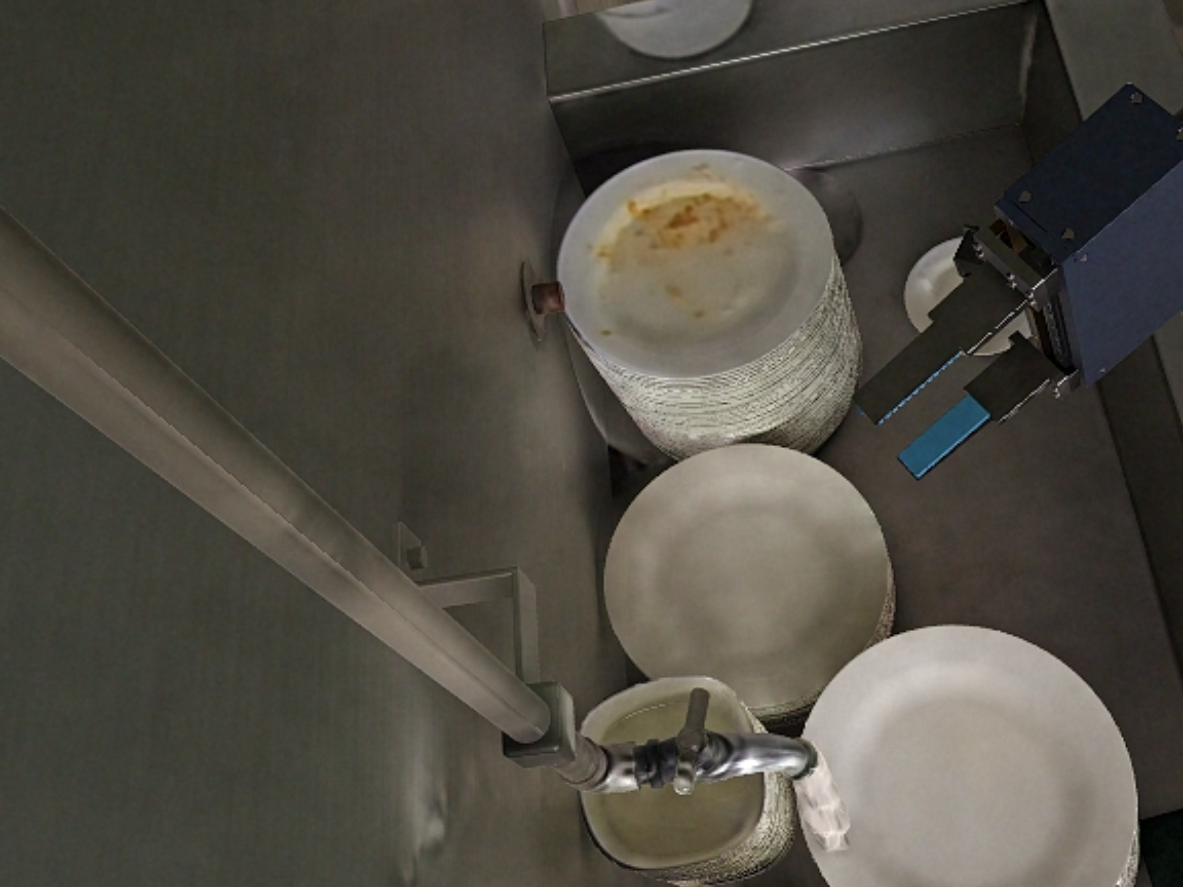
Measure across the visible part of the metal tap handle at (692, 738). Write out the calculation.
Actual size ≈ 5.2 cm
Endpoints: (677, 792), (706, 690)
Size in the image = √((706 - 677)² + (792 - 690)²) = 106 px
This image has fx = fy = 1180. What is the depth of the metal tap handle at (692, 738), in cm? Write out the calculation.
Depth = focal length · actual size / size in the image = 1180 · 5.2 / 106 = 57.9 cm
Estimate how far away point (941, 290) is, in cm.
124.4
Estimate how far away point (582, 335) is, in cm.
104.7
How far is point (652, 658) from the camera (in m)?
1.02
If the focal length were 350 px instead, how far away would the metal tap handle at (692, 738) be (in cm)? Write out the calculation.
Depth = focal length · actual size / size in the image = 350 · 5.2 / 106 = 17.2 cm
